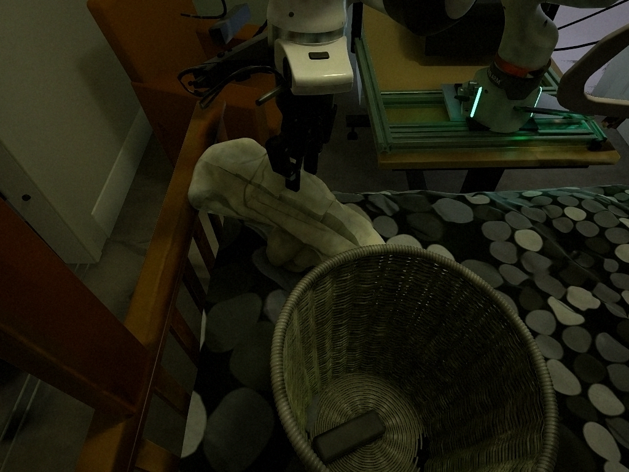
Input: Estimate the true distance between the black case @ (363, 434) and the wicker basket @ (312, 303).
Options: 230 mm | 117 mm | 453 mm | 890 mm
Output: 230 mm
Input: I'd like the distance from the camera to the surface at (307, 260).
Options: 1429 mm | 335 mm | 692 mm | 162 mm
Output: 692 mm
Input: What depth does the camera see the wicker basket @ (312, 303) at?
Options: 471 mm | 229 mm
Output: 471 mm
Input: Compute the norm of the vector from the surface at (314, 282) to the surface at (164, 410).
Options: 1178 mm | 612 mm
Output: 1178 mm
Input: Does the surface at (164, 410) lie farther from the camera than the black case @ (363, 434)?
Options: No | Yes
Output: Yes
